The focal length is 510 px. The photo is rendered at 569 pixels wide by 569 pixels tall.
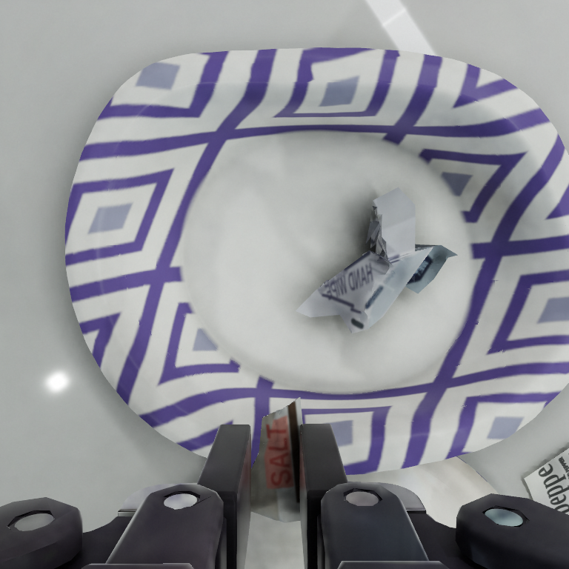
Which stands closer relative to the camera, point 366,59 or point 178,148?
point 366,59

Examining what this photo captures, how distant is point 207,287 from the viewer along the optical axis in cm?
18.6

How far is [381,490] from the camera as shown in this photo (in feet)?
0.247

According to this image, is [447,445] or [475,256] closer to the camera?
[447,445]

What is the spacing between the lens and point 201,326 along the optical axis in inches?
7.33

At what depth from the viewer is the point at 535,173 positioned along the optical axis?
0.152m

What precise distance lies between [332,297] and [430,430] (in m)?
0.052

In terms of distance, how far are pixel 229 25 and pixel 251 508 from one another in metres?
0.157

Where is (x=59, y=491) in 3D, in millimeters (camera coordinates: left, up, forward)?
(85, -78, 193)

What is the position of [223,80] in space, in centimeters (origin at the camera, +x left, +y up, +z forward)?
(1.7, 5.8, 14.6)

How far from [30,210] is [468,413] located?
6.47 inches

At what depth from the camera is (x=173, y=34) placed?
0.592 ft

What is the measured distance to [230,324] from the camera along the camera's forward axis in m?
0.188

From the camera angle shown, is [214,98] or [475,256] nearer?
[214,98]

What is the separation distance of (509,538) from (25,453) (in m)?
0.183

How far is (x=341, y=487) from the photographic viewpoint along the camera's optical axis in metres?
0.076

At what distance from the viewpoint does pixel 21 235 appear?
0.186 meters
